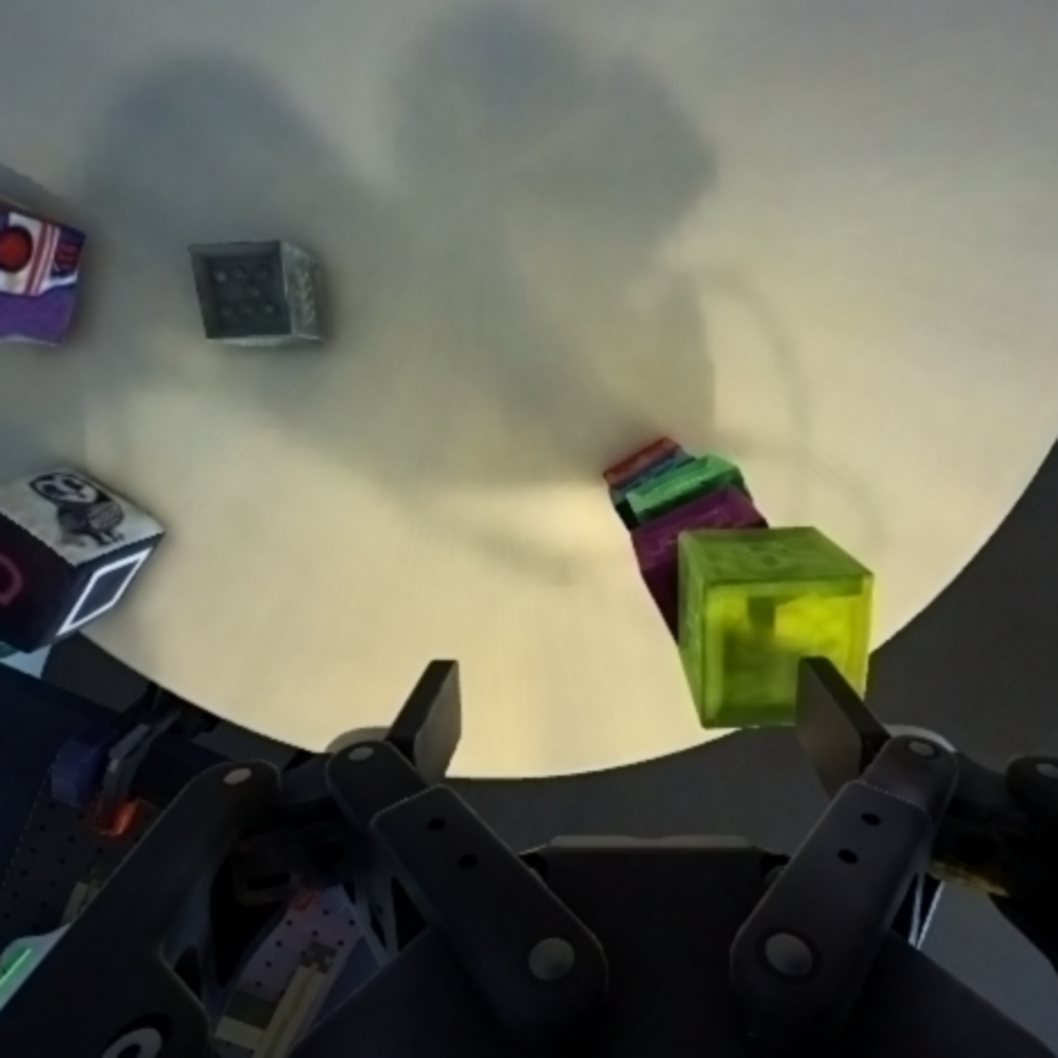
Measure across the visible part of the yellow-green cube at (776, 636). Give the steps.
True size: about 7.5 cm
Edge pixels: (776, 527), (776, 725)
Size in pixels = 725 - 527 = 198 px
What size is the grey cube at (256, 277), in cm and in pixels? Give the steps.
True size: about 6.7 cm
Edge pixels: (254, 240), (261, 345)
Size in pixels = sqrt((261 - 254)^2 + (345 - 240)^2) = 105 px
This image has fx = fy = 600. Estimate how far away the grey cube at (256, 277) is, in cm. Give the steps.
Depth = focal length * true size / size in pixels = 600 * 6.7 / 105 = 38.3 cm
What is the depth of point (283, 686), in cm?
48.2
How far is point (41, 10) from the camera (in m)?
0.38
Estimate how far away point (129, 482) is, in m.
0.44
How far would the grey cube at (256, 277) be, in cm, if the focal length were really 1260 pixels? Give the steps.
Depth = focal length * true size / size in pixels = 1260 * 6.7 / 105 = 80.4 cm
